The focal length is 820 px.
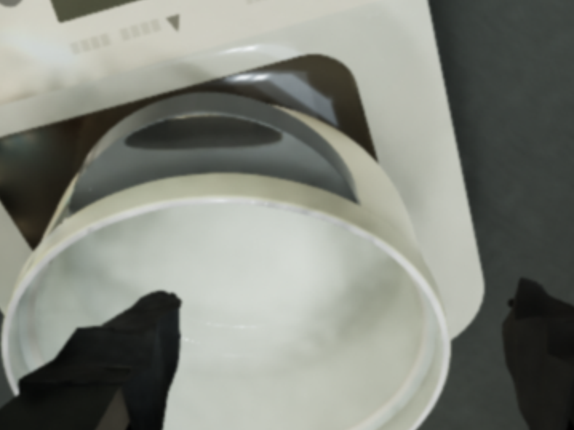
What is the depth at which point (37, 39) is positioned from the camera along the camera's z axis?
22.3 centimetres

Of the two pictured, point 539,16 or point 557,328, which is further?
point 539,16

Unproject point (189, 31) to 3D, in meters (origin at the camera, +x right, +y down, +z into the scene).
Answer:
(-0.026, -0.049, 0.219)

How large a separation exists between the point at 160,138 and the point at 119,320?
0.06 metres

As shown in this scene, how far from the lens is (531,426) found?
0.13m

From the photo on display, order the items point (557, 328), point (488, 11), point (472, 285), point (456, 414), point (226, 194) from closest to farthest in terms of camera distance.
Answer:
point (557, 328) → point (226, 194) → point (488, 11) → point (472, 285) → point (456, 414)

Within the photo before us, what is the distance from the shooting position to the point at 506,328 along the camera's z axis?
0.452 feet

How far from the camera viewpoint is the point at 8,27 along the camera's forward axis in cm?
22.2

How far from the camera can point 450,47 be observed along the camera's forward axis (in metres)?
0.26

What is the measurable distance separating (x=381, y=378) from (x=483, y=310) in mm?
101

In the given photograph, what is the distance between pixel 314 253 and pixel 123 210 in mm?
93

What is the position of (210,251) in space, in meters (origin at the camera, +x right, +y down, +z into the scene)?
(-0.024, 0.012, 0.259)

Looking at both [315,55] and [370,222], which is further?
[315,55]

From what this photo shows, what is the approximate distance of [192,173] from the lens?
0.18 metres

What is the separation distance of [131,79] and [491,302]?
0.582 feet

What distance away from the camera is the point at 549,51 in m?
0.26

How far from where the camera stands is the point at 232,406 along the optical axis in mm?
268

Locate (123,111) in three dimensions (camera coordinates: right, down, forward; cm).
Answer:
(-4.6, -2.9, 23.1)

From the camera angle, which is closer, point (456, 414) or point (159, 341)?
point (159, 341)

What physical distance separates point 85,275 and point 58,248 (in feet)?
0.24

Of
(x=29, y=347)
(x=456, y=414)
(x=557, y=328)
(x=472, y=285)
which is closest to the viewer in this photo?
(x=557, y=328)

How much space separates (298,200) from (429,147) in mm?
74

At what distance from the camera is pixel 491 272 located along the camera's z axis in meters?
0.32
